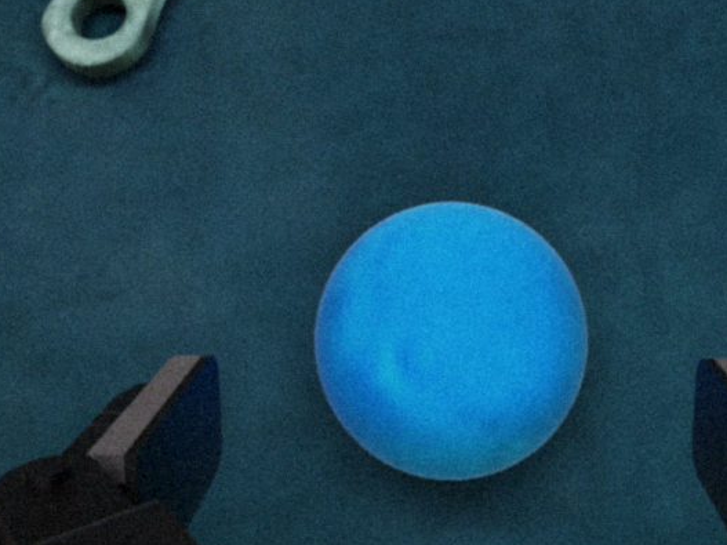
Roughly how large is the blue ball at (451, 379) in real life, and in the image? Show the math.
Real size ~ 5.9 cm
Opposite edges: (451, 201), (451, 480)
Size in the image = 480 - 201 = 279 px
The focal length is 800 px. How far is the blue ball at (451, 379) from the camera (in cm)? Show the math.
Distance = focal length * real size / size in the image = 800 * 5.9 / 279 = 16.9 cm
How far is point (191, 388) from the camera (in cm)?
12.7
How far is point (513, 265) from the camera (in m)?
0.17
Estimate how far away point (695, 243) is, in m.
0.23
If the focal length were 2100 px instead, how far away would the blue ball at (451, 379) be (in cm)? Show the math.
Distance = focal length * real size / size in the image = 2100 * 5.9 / 279 = 44.4 cm
